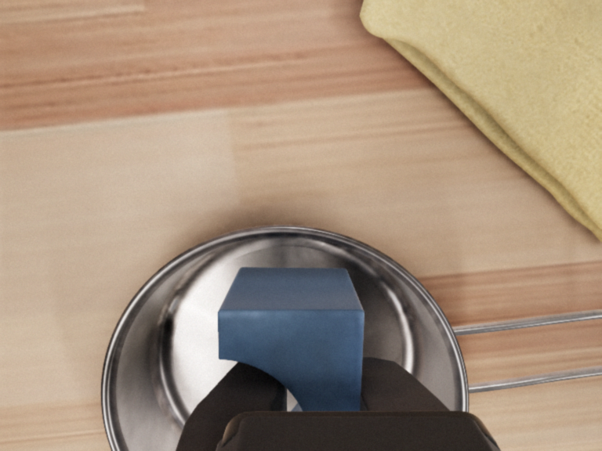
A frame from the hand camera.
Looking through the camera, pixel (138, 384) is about 12.3cm away.
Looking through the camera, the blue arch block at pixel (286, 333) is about 8.3cm away.
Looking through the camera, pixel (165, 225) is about 13.0cm away.
